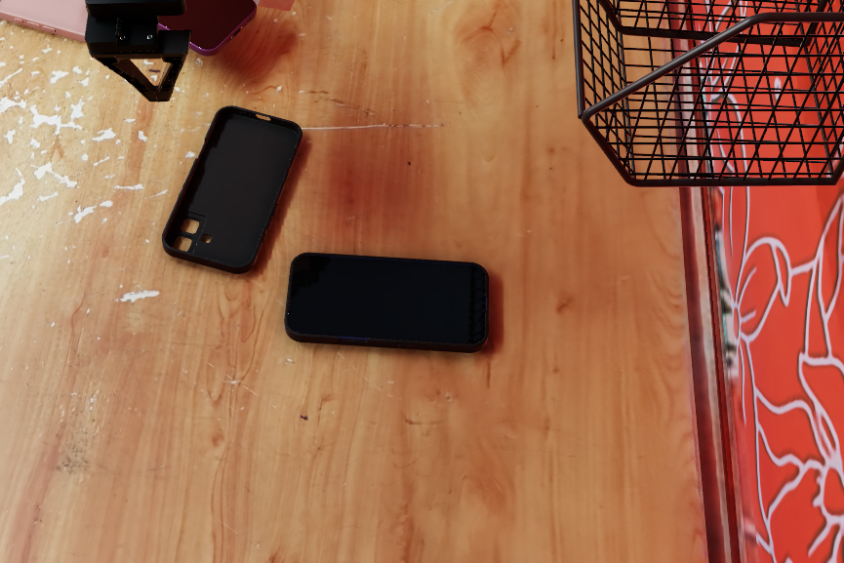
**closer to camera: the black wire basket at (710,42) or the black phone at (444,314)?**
The nearer one is the black wire basket.

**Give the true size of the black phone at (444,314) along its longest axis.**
I make the black phone at (444,314) about 14.6 centimeters.

